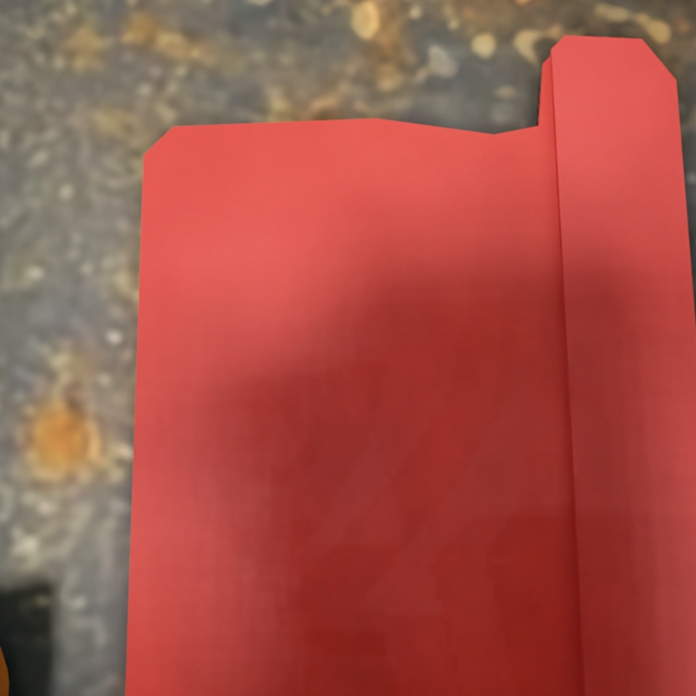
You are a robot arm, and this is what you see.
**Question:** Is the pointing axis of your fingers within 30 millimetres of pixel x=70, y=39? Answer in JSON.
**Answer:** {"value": false}

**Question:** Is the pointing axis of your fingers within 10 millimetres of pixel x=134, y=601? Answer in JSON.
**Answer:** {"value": false}

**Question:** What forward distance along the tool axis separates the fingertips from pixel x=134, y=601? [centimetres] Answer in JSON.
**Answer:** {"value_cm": 1.3}

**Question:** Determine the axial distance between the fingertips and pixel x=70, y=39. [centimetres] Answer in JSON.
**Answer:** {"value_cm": 6.0}

